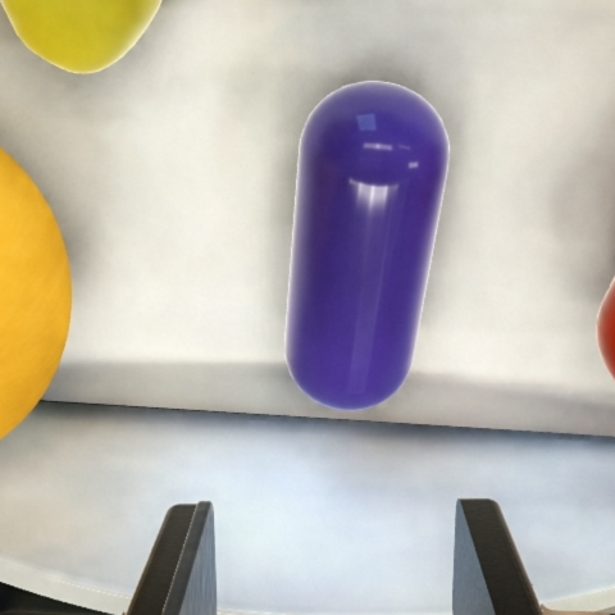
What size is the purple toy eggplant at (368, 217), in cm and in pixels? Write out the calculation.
Physical size ≈ 6.4 cm
Endpoints: (354, 409), (379, 80)
Size in pixels = sqrt((379 - 354)^2 + (409 - 80)^2) = 330 px
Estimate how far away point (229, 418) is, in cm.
21.8
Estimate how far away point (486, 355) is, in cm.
20.6
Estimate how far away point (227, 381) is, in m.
0.210
